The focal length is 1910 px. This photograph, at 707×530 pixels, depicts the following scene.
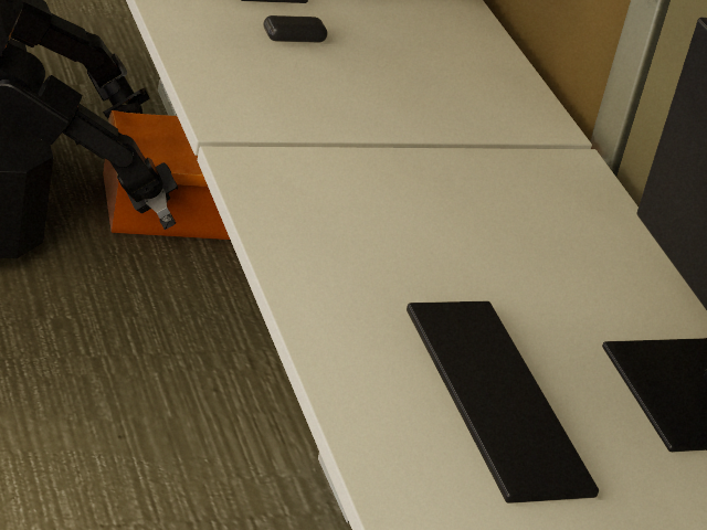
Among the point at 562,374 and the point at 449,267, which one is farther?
the point at 449,267

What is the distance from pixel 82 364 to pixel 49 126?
488 millimetres

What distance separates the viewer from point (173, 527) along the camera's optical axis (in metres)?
3.387

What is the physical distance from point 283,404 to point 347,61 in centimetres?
75.5

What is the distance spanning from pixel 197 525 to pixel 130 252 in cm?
86.8

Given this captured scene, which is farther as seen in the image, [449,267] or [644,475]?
[449,267]

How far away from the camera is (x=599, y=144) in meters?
3.280

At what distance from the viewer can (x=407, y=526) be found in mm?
2330

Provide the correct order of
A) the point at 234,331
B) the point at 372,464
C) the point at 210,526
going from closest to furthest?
1. the point at 372,464
2. the point at 210,526
3. the point at 234,331

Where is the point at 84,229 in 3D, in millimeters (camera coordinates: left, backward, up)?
(581, -4133, 78)

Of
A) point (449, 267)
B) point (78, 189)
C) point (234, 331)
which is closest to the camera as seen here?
point (449, 267)

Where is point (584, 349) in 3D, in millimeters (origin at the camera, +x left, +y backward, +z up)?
(-330, -2729, -121)

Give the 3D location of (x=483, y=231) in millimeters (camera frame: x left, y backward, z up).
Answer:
(-200, -2952, 52)

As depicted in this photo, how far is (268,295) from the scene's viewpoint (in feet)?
8.835

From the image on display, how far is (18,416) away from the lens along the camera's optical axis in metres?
3.561

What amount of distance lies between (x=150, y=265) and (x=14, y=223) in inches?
12.92

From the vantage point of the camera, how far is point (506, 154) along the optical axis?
10.421 feet

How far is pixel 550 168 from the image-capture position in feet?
10.379

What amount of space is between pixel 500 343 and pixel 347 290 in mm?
237

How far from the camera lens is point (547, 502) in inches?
95.25

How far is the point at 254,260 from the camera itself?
2.762m

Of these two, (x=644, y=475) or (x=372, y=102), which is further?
(x=372, y=102)

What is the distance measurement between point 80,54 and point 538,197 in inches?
58.79
